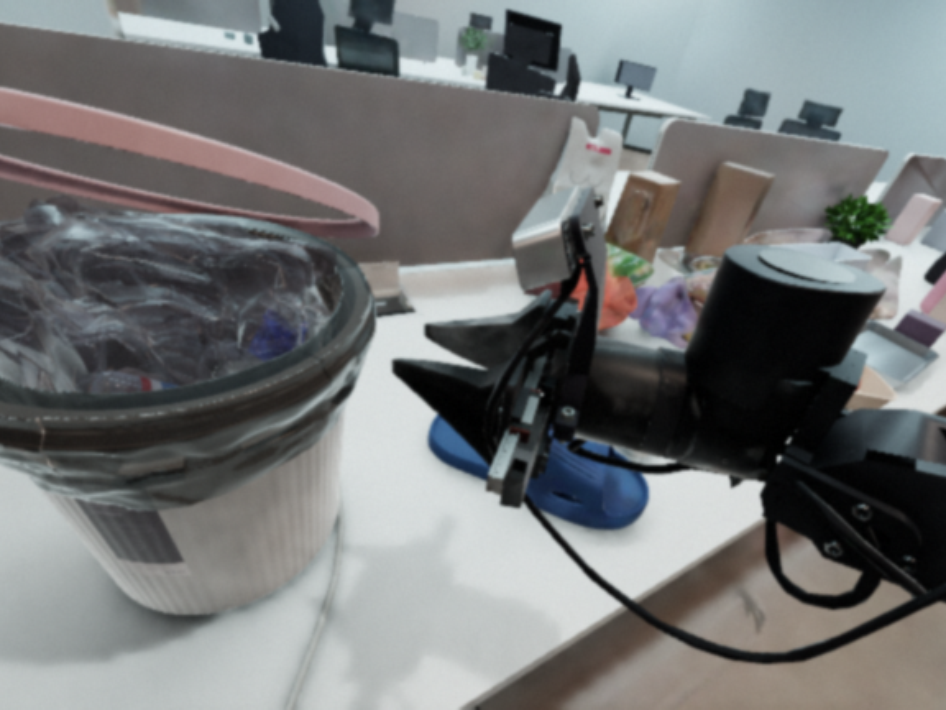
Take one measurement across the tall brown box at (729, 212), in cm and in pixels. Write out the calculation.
Physical span ≈ 13.7 cm
Edges: (704, 202), (752, 222)
Span in pixels = √((752 - 704)² + (222 - 202)²) = 52 px
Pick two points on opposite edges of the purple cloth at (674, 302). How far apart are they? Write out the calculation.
Physical span ≈ 11.8 cm
Edges: (660, 338), (684, 281)
Span in pixels = √((684 - 660)² + (338 - 281)²) = 62 px
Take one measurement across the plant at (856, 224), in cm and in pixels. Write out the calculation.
Physical span ≈ 17.5 cm
Edges: (846, 197), (864, 243)
Span in pixels = √((864 - 846)² + (243 - 197)²) = 49 px
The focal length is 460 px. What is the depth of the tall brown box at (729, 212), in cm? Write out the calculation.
Distance from the camera = focal length · physical span / span in pixels = 460 · 13.7 / 52 = 121.2 cm
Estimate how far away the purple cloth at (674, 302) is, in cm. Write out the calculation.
Distance from the camera = focal length · physical span / span in pixels = 460 · 11.8 / 62 = 87.5 cm
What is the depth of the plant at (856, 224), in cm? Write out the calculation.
Distance from the camera = focal length · physical span / span in pixels = 460 · 17.5 / 49 = 164.3 cm
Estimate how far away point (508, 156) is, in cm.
87.0
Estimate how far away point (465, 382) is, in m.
0.227
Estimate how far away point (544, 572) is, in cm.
47.2
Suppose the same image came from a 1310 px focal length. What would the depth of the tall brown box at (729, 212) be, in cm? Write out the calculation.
Distance from the camera = focal length · physical span / span in pixels = 1310 · 13.7 / 52 = 345.1 cm
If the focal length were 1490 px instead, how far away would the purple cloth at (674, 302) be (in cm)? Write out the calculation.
Distance from the camera = focal length · physical span / span in pixels = 1490 · 11.8 / 62 = 283.6 cm
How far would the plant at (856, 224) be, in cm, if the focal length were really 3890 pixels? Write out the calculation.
Distance from the camera = focal length · physical span / span in pixels = 3890 · 17.5 / 49 = 1389.3 cm
